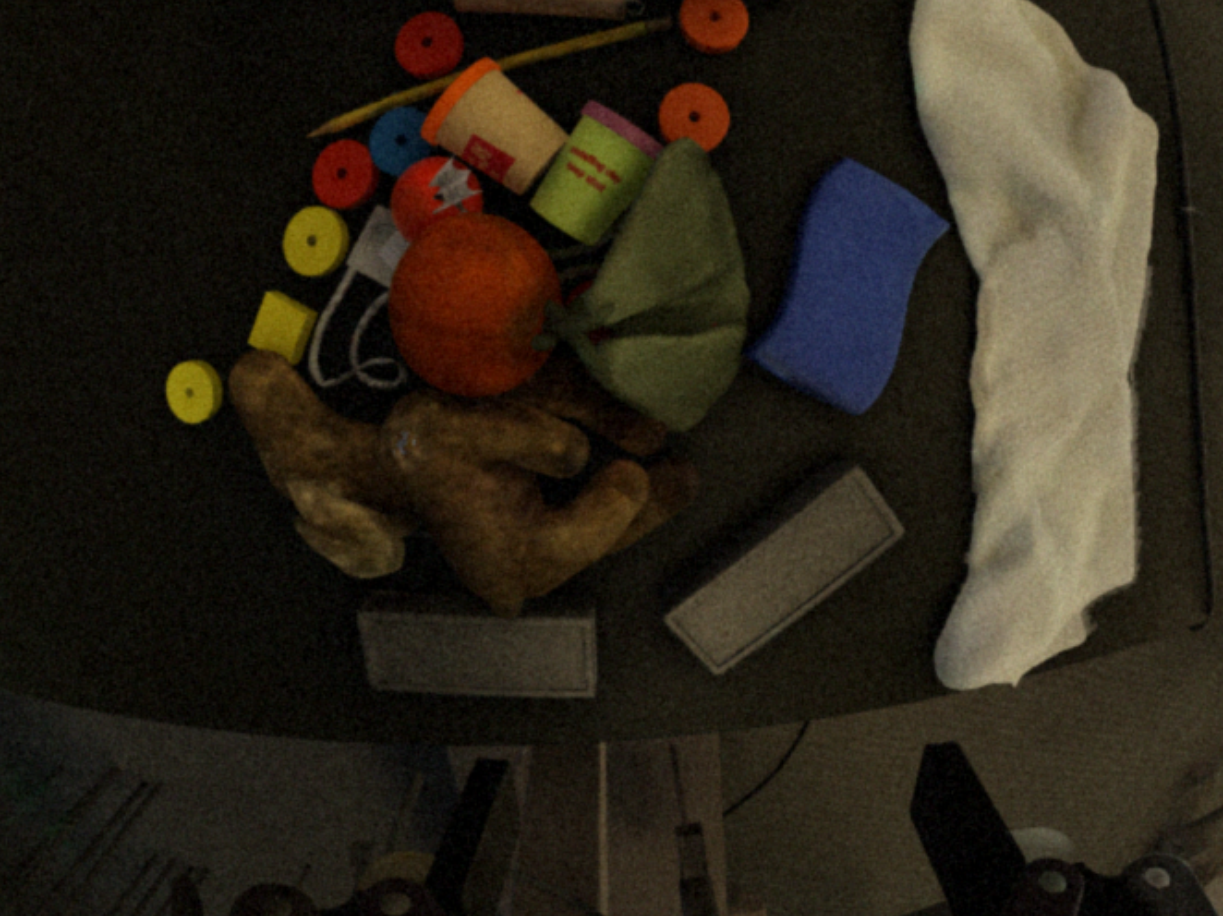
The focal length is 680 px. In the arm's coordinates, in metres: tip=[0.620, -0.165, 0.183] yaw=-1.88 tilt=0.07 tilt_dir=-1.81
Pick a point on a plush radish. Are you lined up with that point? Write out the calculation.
Plush radish: pixel (473, 294)
Where the gripper would land: (658, 503)
Gap right in the picture ~ -0.074 m
Gap up in the picture ~ 0.099 m
Picture right, in the arm's axes = (cos(yaw), sin(yaw)) = (cos(-1.88), sin(-1.88)) = (-0.304, -0.953)
Picture up, in the arm's axes = (-sin(yaw), cos(yaw)) = (0.953, -0.304)
Move = gap right * picture right + gap up * picture up = -0.074 * (-0.304, -0.953) + 0.099 * (0.953, -0.304) = (0.117, 0.040) m
Goal = tip + move = (0.620, -0.165) + (0.117, 0.040) = (0.737, -0.125) m
Distance to move = sqrt(0.117**2 + 0.040**2) = 0.124 m
Lined up (within 0.02 m)? 0.124 >= 0.02, so no
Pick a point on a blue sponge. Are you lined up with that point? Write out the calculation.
Blue sponge: pixel (887, 237)
Where the gripper would land: (658, 503)
Gap right in the picture ~ 0.114 m
Gap up in the picture ~ 0.129 m
Picture right, in the arm's axes = (cos(yaw), sin(yaw)) = (cos(-1.88), sin(-1.88)) = (-0.304, -0.953)
Picture up, in the arm's axes = (-sin(yaw), cos(yaw)) = (0.953, -0.304)
Move = gap right * picture right + gap up * picture up = 0.114 * (-0.304, -0.953) + 0.129 * (0.953, -0.304) = (0.088, -0.148) m
Goal = tip + move = (0.620, -0.165) + (0.088, -0.148) = (0.708, -0.313) m
Distance to move = sqrt(0.088**2 + (-0.148)**2) = 0.172 m
Lined up (within 0.02 m)? 0.172 >= 0.02, so no
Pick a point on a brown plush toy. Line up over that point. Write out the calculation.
Brown plush toy: pixel (459, 440)
Where the gripper would land: (658, 503)
Gap right in the picture ~ -0.088 m
Gap up in the picture ~ 0.038 m
Picture right, in the arm's axes = (cos(yaw), sin(yaw)) = (cos(-1.88), sin(-1.88)) = (-0.304, -0.953)
Picture up, in the arm's axes = (-sin(yaw), cos(yaw)) = (0.953, -0.304)
Move = gap right * picture right + gap up * picture up = -0.088 * (-0.304, -0.953) + 0.038 * (0.953, -0.304) = (0.063, 0.072) m
Goal = tip + move = (0.620, -0.165) + (0.063, 0.072) = (0.683, -0.093) m
Distance to move = sqrt(0.063**2 + 0.072**2) = 0.096 m
Lined up before moving (within 0.02 m)? 0.096 >= 0.02, so no
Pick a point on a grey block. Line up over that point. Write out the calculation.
Grey block: pixel (484, 652)
Where the gripper would land: (658, 503)
Gap right in the picture ~ -0.091 m
Gap up in the picture ~ -0.080 m
Picture right, in the arm's axes = (cos(yaw), sin(yaw)) = (cos(-1.88), sin(-1.88)) = (-0.304, -0.953)
Picture up, in the arm's axes = (-sin(yaw), cos(yaw)) = (0.953, -0.304)
Move = gap right * picture right + gap up * picture up = -0.091 * (-0.304, -0.953) + (-0.080) * (0.953, -0.304) = (-0.049, 0.111) m
Goal = tip + move = (0.620, -0.165) + (-0.049, 0.111) = (0.571, -0.054) m
Distance to move = sqrt((-0.049)**2 + 0.111**2) = 0.121 m
Lined up before moving (within 0.02 m)? 0.121 >= 0.02, so no
